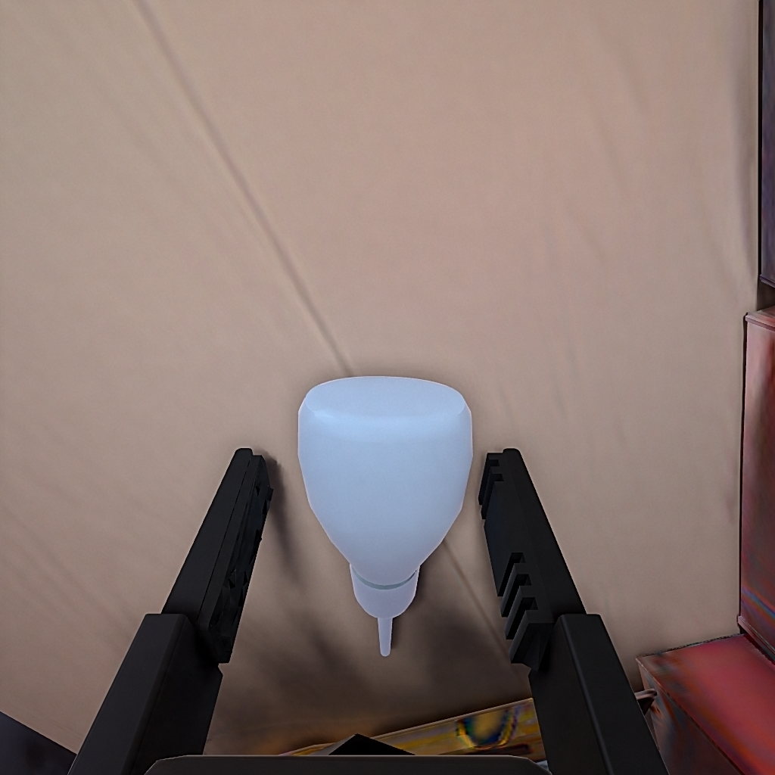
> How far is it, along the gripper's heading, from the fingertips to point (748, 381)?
1 cm
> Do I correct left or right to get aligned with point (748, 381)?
Right
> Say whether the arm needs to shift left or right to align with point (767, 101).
Right
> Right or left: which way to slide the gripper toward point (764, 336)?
Right
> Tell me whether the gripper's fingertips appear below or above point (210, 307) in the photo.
Below
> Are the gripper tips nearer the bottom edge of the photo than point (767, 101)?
Yes
